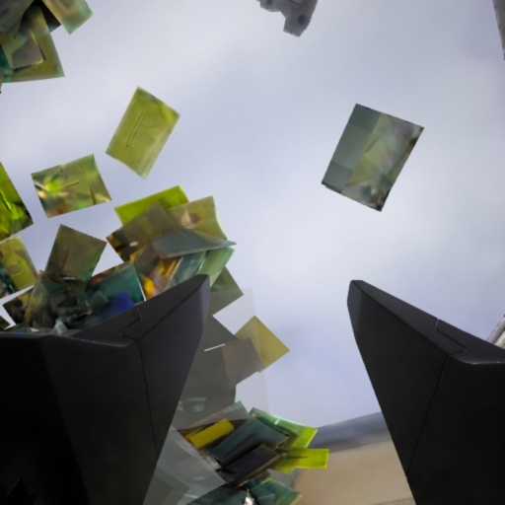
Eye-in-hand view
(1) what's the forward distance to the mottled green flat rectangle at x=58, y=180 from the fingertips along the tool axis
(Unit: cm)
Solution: About 7.4 centimeters, forward only.
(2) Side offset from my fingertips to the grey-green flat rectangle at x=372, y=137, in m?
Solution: From here, 0.049 meters to the right.
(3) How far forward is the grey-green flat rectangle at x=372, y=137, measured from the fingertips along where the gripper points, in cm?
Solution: 7.1 centimeters ahead.
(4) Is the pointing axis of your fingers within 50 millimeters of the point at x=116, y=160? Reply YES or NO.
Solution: NO
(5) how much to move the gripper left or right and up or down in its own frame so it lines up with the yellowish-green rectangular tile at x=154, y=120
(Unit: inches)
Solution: The gripper should go 2.7 inches to the left and 2.4 inches up.
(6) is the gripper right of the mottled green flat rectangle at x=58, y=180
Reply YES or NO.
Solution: YES
